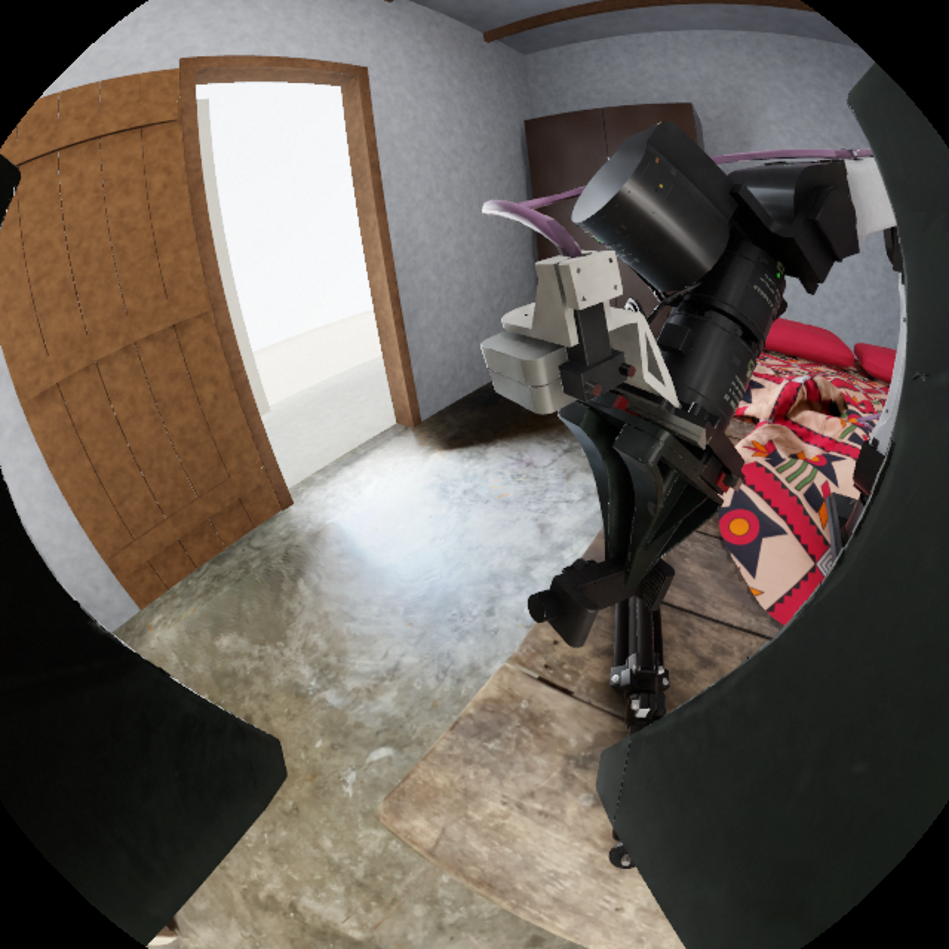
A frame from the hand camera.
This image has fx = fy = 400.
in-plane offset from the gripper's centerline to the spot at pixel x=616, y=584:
Right 9.5 cm; up 0.9 cm
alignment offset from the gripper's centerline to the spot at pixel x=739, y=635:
Right 29.2 cm; down 8.3 cm
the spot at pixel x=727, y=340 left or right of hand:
Right
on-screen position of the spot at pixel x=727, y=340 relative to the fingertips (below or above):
Above
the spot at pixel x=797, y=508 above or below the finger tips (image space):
Above
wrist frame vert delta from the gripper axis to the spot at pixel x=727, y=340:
Up 13.3 cm
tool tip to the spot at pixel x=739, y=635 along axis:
27.5 cm
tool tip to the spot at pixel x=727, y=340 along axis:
7.3 cm
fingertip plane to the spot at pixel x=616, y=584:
15.5 cm
